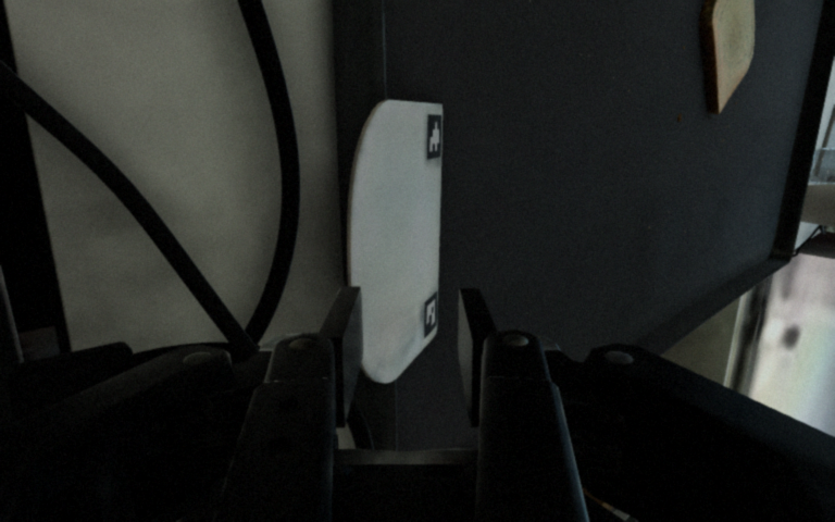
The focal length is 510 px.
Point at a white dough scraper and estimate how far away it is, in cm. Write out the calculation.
Position in the image: (407, 153)
Edge pixels: (389, 382), (396, 100)
Apparent size = sqrt((396 - 389)^2 + (382 - 100)^2) = 282 px
Actual size: about 11.6 cm
Depth = focal length * actual size / apparent size = 510 * 11.6 / 282 = 21.0 cm
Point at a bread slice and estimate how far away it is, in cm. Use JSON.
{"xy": [712, 79], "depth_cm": 45.4}
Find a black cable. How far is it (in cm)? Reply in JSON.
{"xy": [137, 209], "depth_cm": 14.2}
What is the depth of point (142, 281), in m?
0.171
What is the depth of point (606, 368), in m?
0.091
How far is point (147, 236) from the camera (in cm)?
16.9
